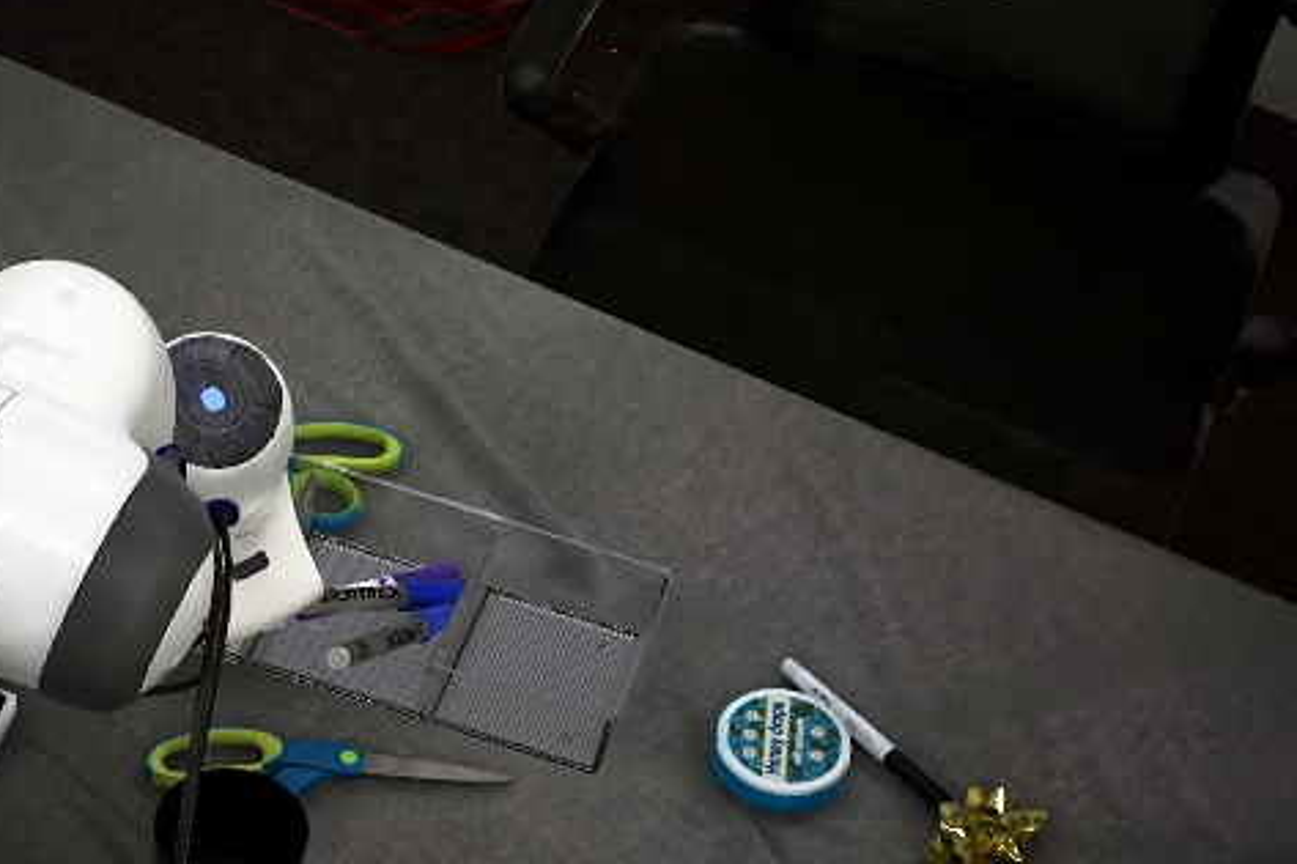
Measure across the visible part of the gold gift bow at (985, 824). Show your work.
Real size ≈ 5.8 cm
Opposite edges: (940, 824), (1044, 824)
Size in the image = 1044 − 940 = 104 px
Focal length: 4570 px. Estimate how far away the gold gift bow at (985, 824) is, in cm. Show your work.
Depth = focal length × real size ÷ size in the image = 4570 × 5.8 ÷ 104 = 254.9 cm
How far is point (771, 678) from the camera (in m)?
2.673
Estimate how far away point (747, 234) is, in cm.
333.9
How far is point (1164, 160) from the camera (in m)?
3.443
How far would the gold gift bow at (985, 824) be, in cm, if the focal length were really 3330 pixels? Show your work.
Depth = focal length × real size ÷ size in the image = 3330 × 5.8 ÷ 104 = 185.7 cm
